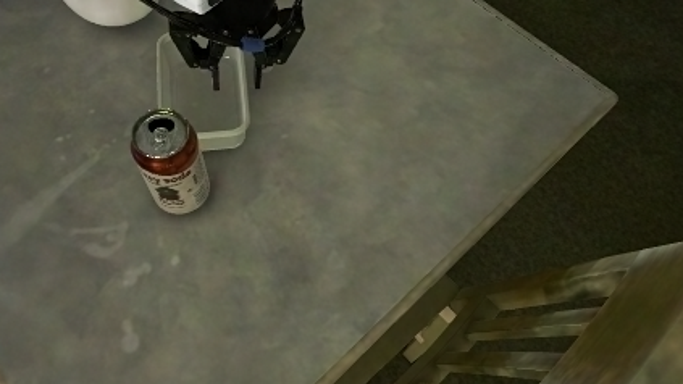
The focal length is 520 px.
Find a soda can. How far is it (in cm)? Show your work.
Position in the image: (170, 165)
Edges: (142, 175), (200, 146)
Span in pixels = √((200 - 142)² + (175 - 146)²) = 65 px
Physical span ≈ 6.3 cm
Distance = focal length × physical span / span in pixels = 520 × 6.3 / 65 = 50.4 cm
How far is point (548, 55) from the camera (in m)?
0.67
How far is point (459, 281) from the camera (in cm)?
133.7
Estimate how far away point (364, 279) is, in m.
0.56
